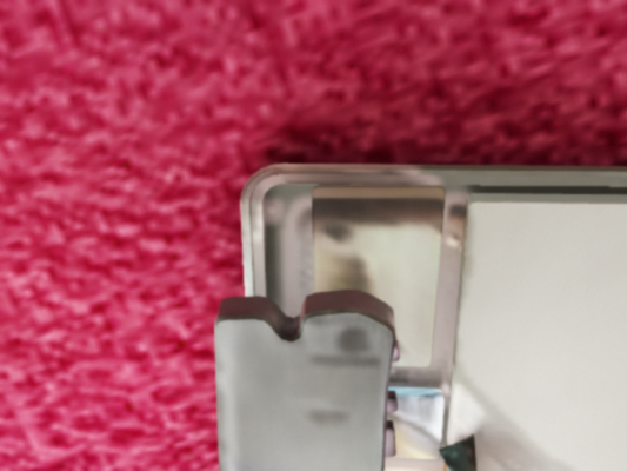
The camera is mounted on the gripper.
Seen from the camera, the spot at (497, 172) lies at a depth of 10.2 centimeters.
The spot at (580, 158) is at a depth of 10.8 centimeters.
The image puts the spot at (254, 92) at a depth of 10.4 centimeters.
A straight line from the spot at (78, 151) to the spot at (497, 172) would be 5.7 centimeters long.
